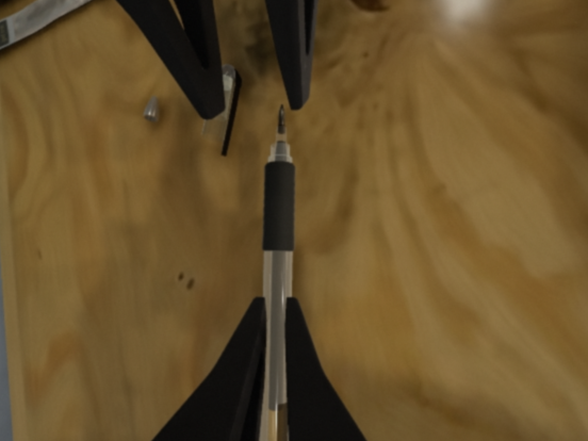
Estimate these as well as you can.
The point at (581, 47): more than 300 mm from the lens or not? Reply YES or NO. NO.
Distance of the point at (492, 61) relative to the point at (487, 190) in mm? 63
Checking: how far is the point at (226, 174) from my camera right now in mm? 200
